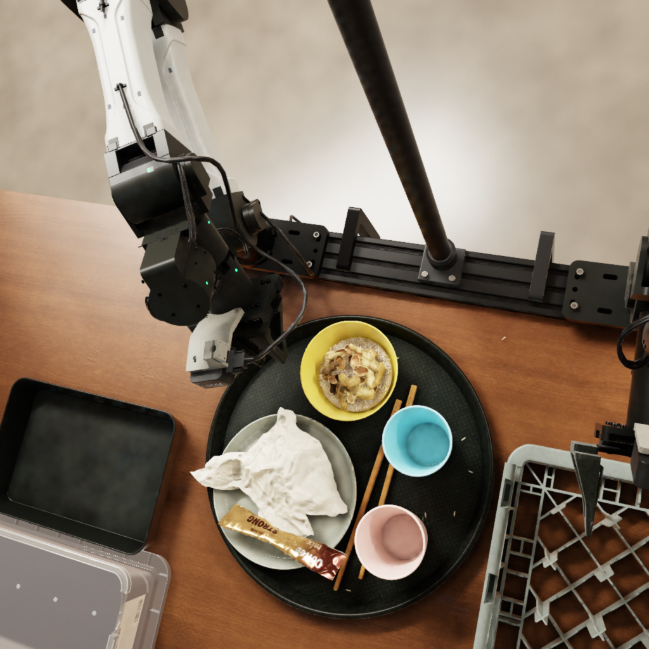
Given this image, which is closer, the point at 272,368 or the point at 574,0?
the point at 272,368

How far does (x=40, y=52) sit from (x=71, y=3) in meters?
1.62

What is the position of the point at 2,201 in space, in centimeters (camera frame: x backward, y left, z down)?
(-113.1, 50.7, -19.4)

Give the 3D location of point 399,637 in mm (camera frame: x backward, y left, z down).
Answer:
(-827, -86, 361)

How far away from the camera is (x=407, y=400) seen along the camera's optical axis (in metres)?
0.87

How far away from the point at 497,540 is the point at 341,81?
55.34 inches

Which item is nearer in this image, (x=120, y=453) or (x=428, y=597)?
(x=428, y=597)

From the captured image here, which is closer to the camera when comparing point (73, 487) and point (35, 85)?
point (73, 487)

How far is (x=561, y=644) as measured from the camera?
0.78 metres

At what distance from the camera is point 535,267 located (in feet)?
2.76

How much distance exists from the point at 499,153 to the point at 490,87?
17.3 cm

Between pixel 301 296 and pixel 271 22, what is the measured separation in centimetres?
126.6

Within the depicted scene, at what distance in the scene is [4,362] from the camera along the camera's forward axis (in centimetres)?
106.6

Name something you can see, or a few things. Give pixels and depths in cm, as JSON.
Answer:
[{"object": "wooden chopstick", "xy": [372, 481], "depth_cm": 85.9}, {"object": "grey dishwasher rack", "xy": [492, 596], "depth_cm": 73.1}, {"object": "blue cup", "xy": [413, 455], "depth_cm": 85.5}, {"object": "pink cup", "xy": [388, 554], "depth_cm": 83.7}, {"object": "food waste shells", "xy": [350, 396], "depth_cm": 85.8}, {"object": "white crumpled tissue", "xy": [292, 470], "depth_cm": 85.4}]

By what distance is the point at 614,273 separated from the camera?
0.81 meters

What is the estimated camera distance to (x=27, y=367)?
1052 mm

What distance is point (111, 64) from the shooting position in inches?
27.57

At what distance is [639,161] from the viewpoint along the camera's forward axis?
158.4 cm
